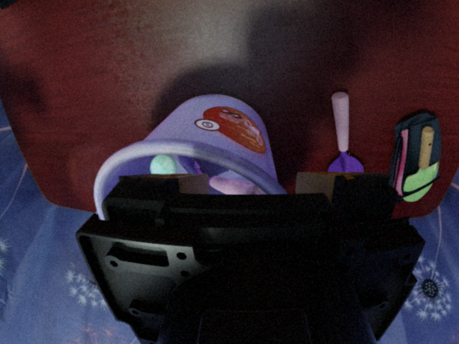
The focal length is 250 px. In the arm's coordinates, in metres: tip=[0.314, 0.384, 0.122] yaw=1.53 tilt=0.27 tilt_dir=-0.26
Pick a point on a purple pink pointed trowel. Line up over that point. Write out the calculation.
Purple pink pointed trowel: pixel (336, 99)
Going straight down, the gripper lands at: (257, 85)
Error right in the picture ≈ 0.104 m
Error up in the picture ≈ -0.005 m
Picture right, in the arm's axes = (cos(yaw), sin(yaw)) = (cos(1.53), sin(1.53)) = (0.041, 0.999)
Picture up, in the arm's axes = (-sin(yaw), cos(yaw)) = (-0.999, 0.041)
Move = error right × picture right + error up × picture up = 0.104 × (0.041, 0.999) + (-0.005) × (-0.999, 0.041) = (0.009, 0.104) m
Goal = tip + move = (0.314, 0.384) + (0.009, 0.104) = (0.323, 0.488) m
Length of the move = √(0.009² + 0.104²) = 0.104 m
Lined up before moving (within 0.02 m)? 0.104 ≥ 0.02, so no
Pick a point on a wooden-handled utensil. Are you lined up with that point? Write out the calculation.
Wooden-handled utensil: pixel (427, 172)
Going straight down, the gripper lands at: (257, 85)
Error right in the picture ≈ 0.303 m
Error up in the picture ≈ -0.121 m
Picture right, in the arm's axes = (cos(yaw), sin(yaw)) = (cos(1.53), sin(1.53)) = (0.041, 0.999)
Picture up, in the arm's axes = (-sin(yaw), cos(yaw)) = (-0.999, 0.041)
Move = error right × picture right + error up × picture up = 0.303 × (0.041, 0.999) + (-0.121) × (-0.999, 0.041) = (0.133, 0.298) m
Goal = tip + move = (0.314, 0.384) + (0.133, 0.298) = (0.447, 0.682) m
Length of the move = √(0.133² + 0.298²) = 0.326 m
Lined up (within 0.02 m)? 0.326 ≥ 0.02, so no
